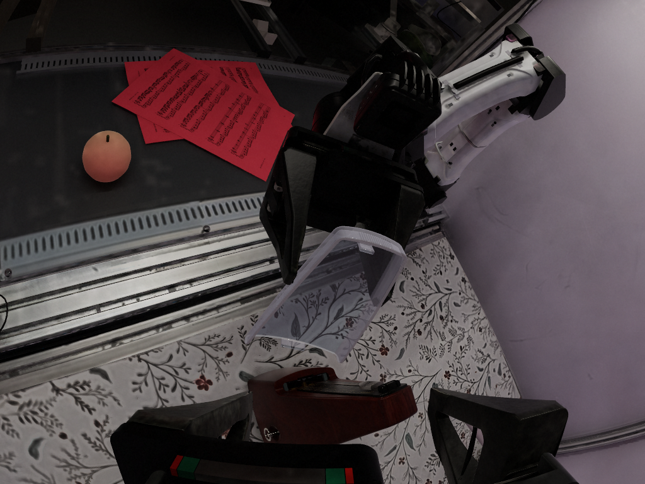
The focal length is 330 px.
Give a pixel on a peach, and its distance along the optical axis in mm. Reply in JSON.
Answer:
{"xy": [114, 162], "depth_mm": 341}

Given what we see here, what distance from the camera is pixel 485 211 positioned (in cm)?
72.5

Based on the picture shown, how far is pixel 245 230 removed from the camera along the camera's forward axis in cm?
46.8

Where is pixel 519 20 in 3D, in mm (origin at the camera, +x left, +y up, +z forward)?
(-453, 508, 539)

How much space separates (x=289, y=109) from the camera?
2.161 ft

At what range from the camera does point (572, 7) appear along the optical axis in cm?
43.6

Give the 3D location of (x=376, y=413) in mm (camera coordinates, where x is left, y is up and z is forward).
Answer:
(-41, -130, 225)

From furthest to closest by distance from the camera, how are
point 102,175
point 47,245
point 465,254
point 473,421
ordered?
1. point 465,254
2. point 102,175
3. point 47,245
4. point 473,421

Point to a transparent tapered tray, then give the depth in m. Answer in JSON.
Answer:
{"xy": [337, 271], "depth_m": 0.190}

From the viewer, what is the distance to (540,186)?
2.005ft

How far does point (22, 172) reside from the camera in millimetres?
303

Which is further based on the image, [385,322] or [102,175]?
[385,322]

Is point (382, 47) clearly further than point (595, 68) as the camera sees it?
No

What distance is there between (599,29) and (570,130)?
9.86 inches

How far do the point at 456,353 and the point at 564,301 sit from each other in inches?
11.79

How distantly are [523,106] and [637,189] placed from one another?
0.380 m

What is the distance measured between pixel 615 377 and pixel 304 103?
3.216ft

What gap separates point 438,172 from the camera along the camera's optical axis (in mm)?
523

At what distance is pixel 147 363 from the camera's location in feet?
1.028
